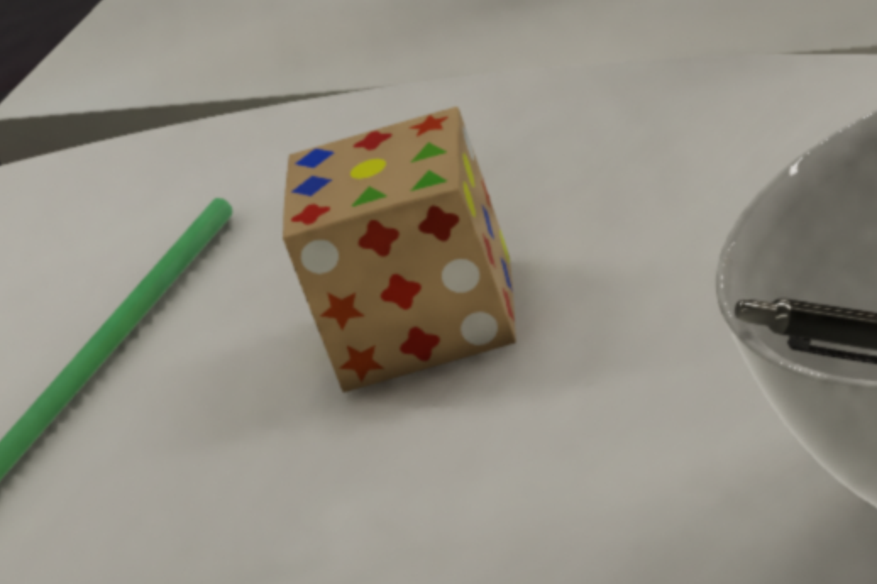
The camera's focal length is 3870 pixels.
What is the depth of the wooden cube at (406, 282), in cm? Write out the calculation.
True size ~ 7.3 cm
Edges: (363, 133), (431, 367)
Apparent size = sqrt((431 - 363)**2 + (367 - 133)**2) = 244 px
Depth = focal length * true size / apparent size = 3870 * 7.3 / 244 = 115.8 cm
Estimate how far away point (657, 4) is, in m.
1.30
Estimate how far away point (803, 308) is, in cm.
91.0
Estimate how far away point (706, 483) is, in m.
1.02
